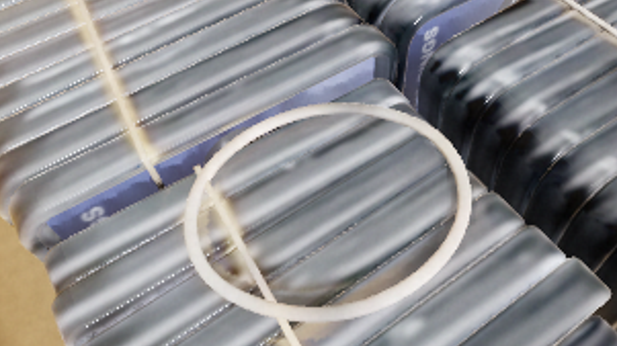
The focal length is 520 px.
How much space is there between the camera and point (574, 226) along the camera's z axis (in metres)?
0.098

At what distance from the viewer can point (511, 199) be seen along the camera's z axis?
0.366 feet

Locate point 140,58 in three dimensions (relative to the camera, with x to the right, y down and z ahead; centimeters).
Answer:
(-3.6, -2.5, 11.5)

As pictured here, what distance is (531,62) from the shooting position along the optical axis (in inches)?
4.34

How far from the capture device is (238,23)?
0.390 feet

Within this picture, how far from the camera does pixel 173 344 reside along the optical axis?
0.087m

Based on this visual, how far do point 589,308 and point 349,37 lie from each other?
72 millimetres

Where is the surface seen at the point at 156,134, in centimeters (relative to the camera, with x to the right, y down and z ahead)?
(-2.9, -0.8, 10.3)

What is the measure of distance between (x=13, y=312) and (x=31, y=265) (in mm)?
14

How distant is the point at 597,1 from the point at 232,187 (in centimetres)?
9.5

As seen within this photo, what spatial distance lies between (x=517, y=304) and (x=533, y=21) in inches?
2.64

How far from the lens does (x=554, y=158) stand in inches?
3.90

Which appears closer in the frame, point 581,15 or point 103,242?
point 103,242

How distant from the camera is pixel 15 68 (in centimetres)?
11.5

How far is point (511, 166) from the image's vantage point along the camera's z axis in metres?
0.106

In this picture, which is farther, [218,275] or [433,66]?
[433,66]

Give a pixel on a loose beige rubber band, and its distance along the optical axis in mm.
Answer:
[335, 109], 108 mm

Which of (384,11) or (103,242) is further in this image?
(384,11)
